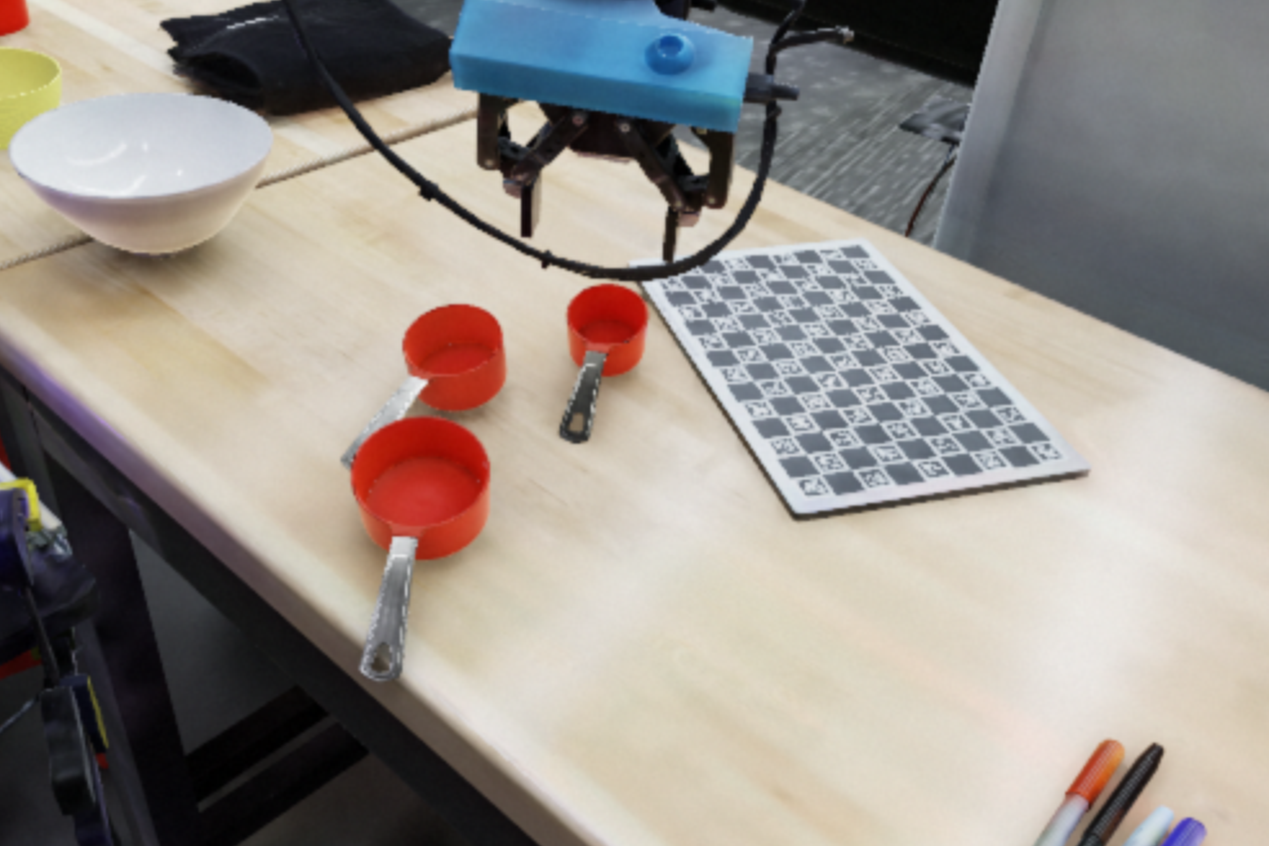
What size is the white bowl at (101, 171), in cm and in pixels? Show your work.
True span ≈ 16.4 cm
Edge pixels: (18, 175), (262, 175)
Apparent span = 262 - 18 = 244 px
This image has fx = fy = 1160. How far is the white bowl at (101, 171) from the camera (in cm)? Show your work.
Depth = focal length · true span / apparent span = 1160 · 16.4 / 244 = 78.0 cm
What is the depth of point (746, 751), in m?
0.54
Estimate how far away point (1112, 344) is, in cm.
83.7
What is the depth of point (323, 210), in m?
0.92
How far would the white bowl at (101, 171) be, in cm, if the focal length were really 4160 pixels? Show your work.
Depth = focal length · true span / apparent span = 4160 · 16.4 / 244 = 279.6 cm
